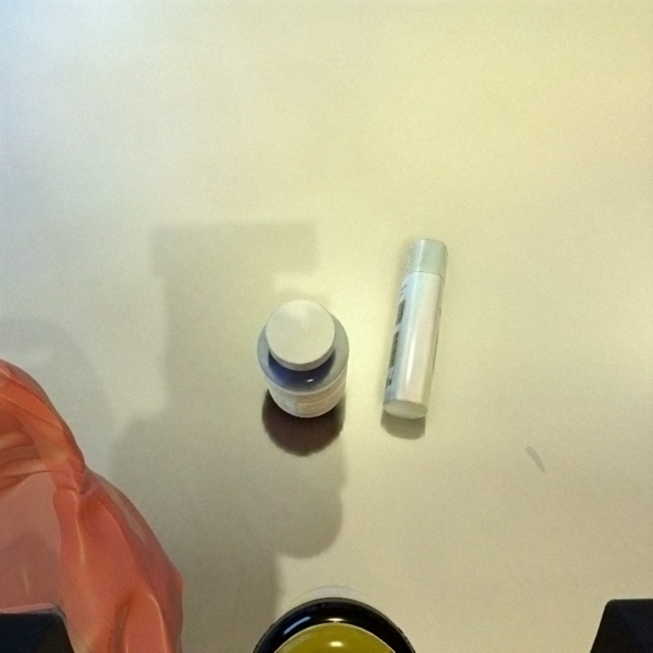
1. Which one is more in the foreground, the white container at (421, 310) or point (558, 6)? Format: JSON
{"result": "white container at (421, 310)"}
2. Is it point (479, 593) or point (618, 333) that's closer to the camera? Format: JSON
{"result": "point (479, 593)"}
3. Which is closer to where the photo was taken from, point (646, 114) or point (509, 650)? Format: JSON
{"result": "point (509, 650)"}
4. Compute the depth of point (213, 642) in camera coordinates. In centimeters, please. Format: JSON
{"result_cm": 34.5}
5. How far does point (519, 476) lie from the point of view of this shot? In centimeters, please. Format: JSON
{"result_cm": 38.0}
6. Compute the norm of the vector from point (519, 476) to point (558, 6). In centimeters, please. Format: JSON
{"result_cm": 44.8}
